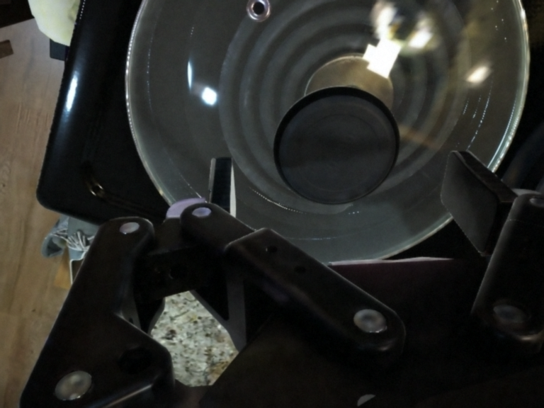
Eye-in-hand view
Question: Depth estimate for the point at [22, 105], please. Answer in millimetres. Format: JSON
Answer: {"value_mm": 1159}

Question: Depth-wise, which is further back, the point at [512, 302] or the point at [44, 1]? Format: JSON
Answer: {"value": "point at [44, 1]"}

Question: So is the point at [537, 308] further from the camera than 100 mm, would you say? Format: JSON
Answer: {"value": false}

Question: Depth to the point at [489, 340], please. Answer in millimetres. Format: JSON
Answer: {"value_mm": 76}

